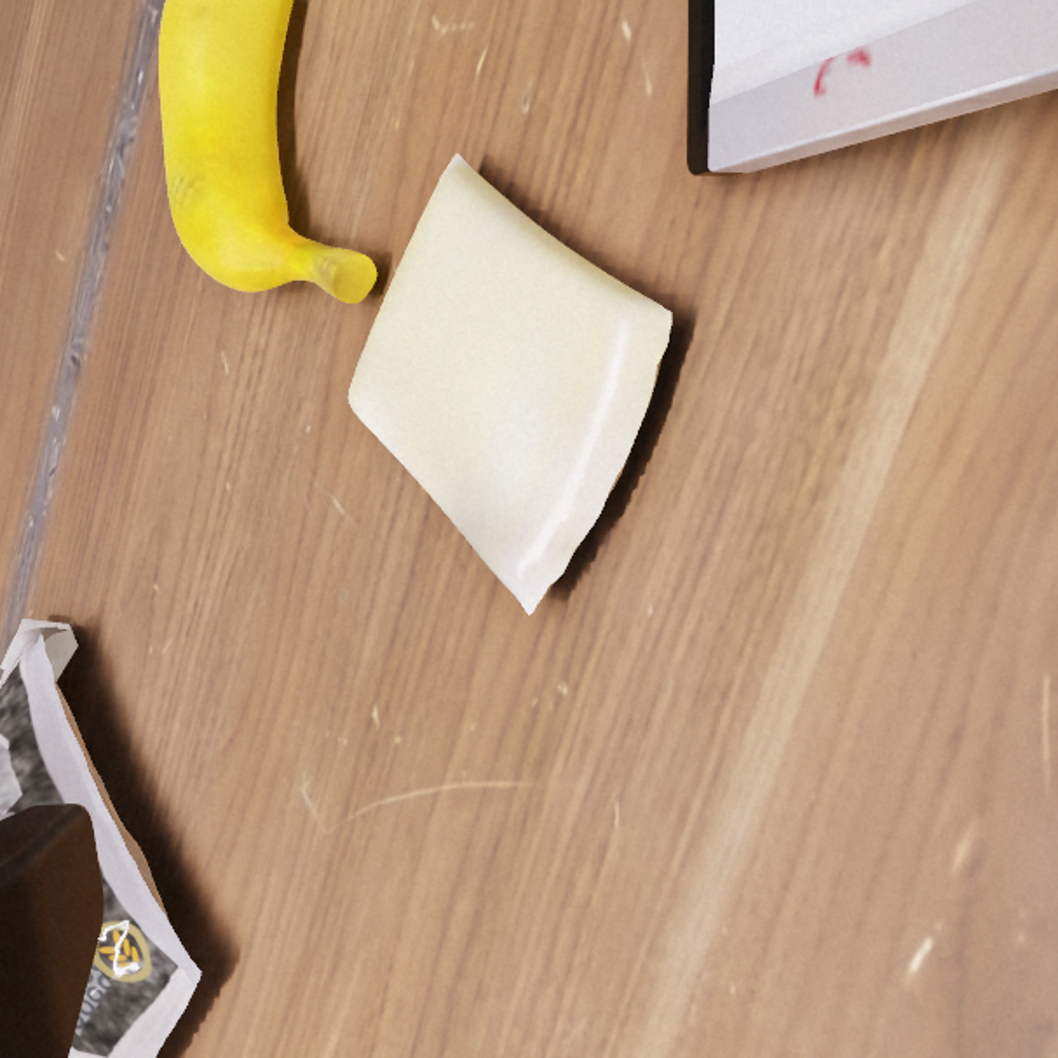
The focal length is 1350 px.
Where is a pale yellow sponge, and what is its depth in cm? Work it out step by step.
Position in the image: (515, 335)
Edge pixels: (420, 483), (586, 260)
Apparent size = sqrt((586 - 420)^2 + (483 - 260)^2) = 278 px
Actual size ≈ 7.2 cm
Distance from the camera = focal length * actual size / apparent size = 1350 * 7.2 / 278 = 35.0 cm
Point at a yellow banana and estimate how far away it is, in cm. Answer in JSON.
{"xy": [206, 196], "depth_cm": 41.0}
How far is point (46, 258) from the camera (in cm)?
54.7
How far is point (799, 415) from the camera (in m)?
0.30
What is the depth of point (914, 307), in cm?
28.4
